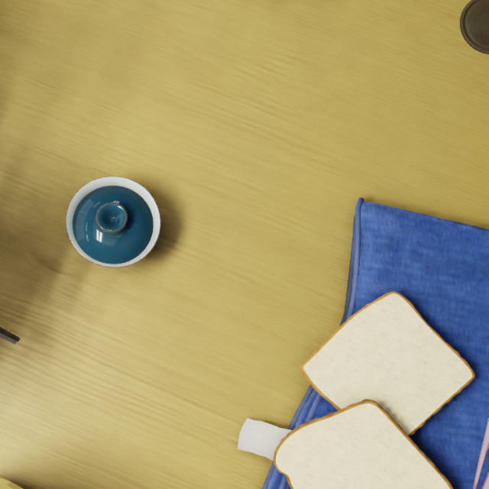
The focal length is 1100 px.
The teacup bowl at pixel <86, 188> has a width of eight centimetres.
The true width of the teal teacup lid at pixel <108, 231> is seven centimetres.
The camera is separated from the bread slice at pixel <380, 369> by ninety-five centimetres.
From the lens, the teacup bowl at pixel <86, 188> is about ninety-eight centimetres away.
